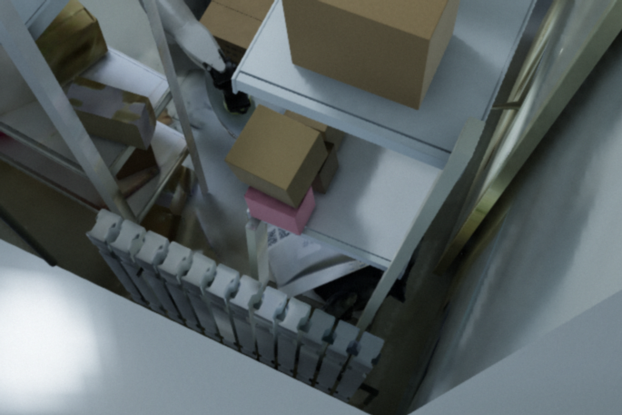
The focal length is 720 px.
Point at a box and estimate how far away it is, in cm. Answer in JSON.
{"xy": [116, 108], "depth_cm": 187.7}
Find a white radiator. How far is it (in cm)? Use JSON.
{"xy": [165, 265], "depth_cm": 185.6}
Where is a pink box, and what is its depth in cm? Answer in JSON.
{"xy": [265, 210], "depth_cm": 163.1}
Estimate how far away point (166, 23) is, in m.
2.04
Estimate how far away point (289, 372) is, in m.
2.42
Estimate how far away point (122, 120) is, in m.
1.87
